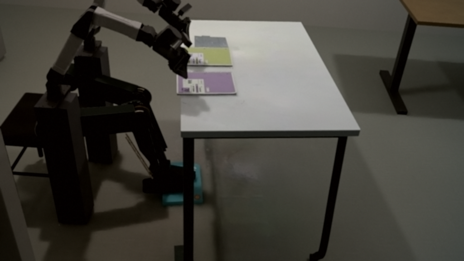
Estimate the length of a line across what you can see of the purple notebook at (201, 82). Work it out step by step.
Real size: about 26.1 cm
Endpoints: (176, 83), (234, 82)
Size in the image = sqrt((234 - 176)^2 + (83 - 82)^2) = 58 px
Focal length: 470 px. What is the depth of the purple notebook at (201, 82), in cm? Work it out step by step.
Distance = focal length * real size / size in the image = 470 * 26.1 / 58 = 211.5 cm
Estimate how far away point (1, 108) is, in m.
3.223
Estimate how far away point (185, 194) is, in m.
1.987
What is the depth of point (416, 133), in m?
3.241
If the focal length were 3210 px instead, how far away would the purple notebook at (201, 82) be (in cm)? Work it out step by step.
Distance = focal length * real size / size in the image = 3210 * 26.1 / 58 = 1444.5 cm
